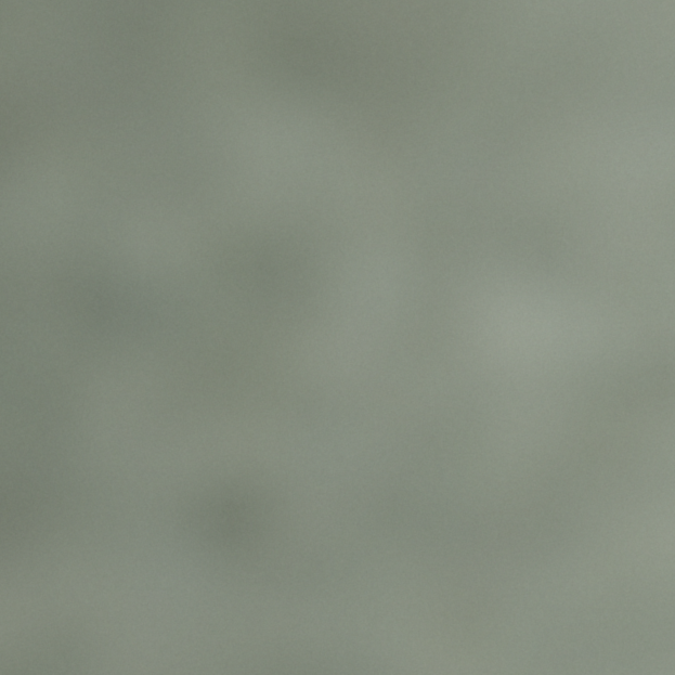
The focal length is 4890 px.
### If I'm looking through this camera, how far away is the point at (x=151, y=485)? A rough figure will do. Say it as you would aloud.
thirteen feet

### From this vantage point, how far off is the point at (x=513, y=633)? A rough figure will do. Say it as you would aloud.
thirteen feet

### Is the point at (x=569, y=661) more distant from the camera than 20 feet?
no

### Please report the distance between the lens and the point at (x=273, y=278). A rough figure will do. Say it as you would aloud.
thirteen feet

### How far back from the lens is the point at (x=657, y=350)? A rough figure will do. Say it as you would aloud.
thirteen feet

### the depth at the point at (x=86, y=468)? A rough figure will do. Say it as you would aloud.
thirteen feet

### 30 feet: is the point at (x=526, y=440) farther than that from the camera?
no

